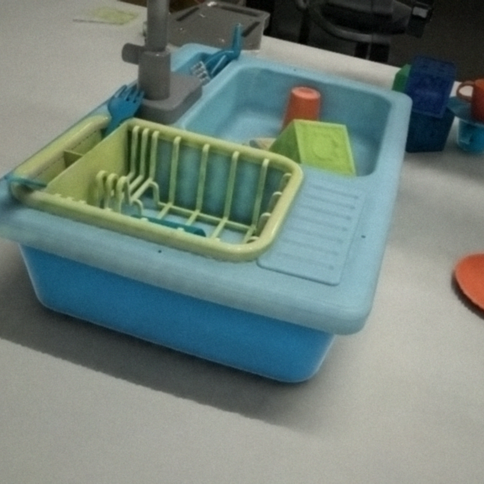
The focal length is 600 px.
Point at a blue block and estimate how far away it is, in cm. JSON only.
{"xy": [434, 89], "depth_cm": 72.0}
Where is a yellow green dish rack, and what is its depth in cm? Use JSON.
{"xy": [79, 159], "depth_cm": 43.3}
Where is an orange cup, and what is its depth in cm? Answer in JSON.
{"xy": [482, 101], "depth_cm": 75.7}
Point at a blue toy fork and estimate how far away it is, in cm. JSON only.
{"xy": [122, 111], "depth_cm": 49.4}
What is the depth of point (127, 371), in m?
0.419
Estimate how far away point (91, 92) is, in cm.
76.9
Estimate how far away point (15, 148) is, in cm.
63.2
